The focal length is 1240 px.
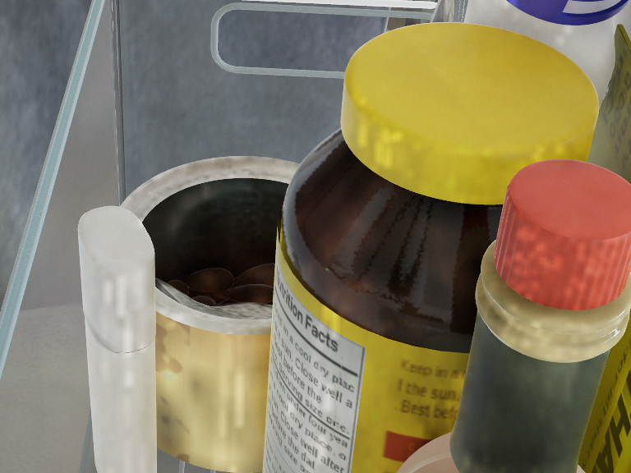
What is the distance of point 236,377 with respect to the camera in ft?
1.18

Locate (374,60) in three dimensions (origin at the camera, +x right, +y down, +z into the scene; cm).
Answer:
(1.3, -3.9, 27.5)

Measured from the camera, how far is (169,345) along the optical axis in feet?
1.18

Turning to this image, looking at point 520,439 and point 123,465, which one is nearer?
point 520,439

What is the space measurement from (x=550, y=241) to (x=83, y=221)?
0.16 m

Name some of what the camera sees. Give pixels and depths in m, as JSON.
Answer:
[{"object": "white rounded stick", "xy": [117, 429], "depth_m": 0.352}]

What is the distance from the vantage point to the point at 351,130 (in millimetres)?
267

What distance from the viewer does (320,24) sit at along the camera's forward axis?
91.5 cm

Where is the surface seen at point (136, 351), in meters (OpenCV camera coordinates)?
(-0.048, 0.031, 0.335)

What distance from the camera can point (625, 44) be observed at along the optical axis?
0.30 meters

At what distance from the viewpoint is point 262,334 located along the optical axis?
0.35m

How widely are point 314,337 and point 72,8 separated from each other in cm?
48.7

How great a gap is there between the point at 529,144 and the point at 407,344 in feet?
0.16

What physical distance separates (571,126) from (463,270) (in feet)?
0.12

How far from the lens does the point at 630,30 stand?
0.34 metres

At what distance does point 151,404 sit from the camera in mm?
352

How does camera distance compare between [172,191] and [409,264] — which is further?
[172,191]

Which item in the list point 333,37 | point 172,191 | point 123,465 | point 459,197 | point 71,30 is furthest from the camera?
point 333,37
